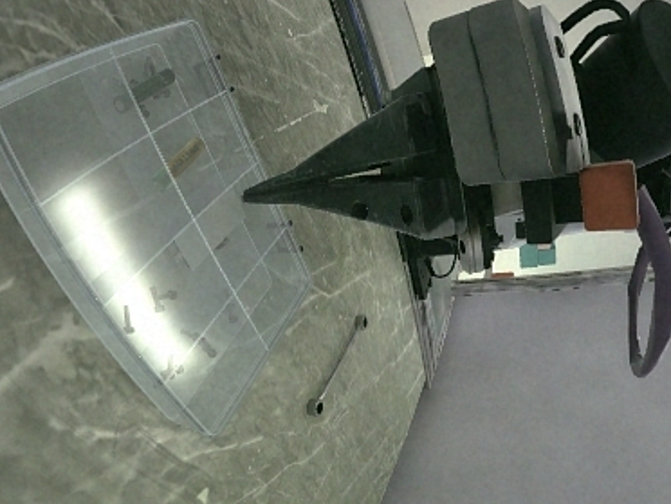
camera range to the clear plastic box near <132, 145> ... 15.2 centimetres.
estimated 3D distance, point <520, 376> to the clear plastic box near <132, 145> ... 72.4 centimetres.
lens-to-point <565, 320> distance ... 74.1 centimetres.
